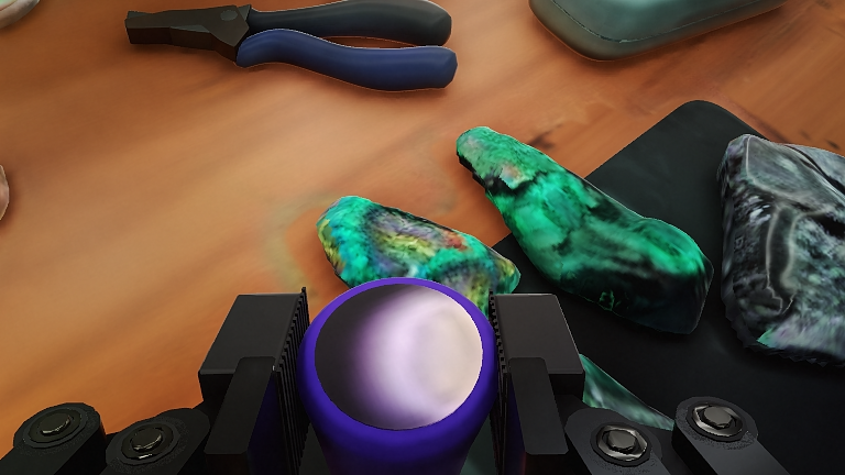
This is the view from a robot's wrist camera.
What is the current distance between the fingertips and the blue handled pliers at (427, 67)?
~7.3 inches
